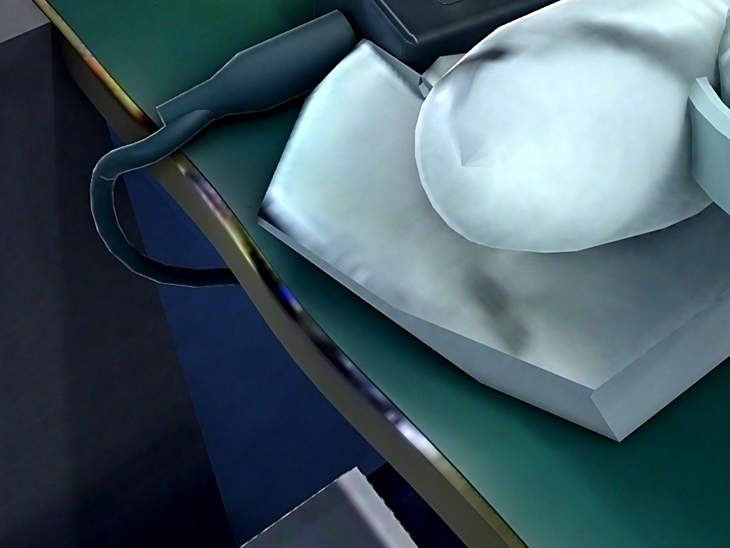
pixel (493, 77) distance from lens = 12.1 cm
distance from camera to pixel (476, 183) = 12.3 cm
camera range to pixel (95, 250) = 31.4 cm
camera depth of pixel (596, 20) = 12.9 cm
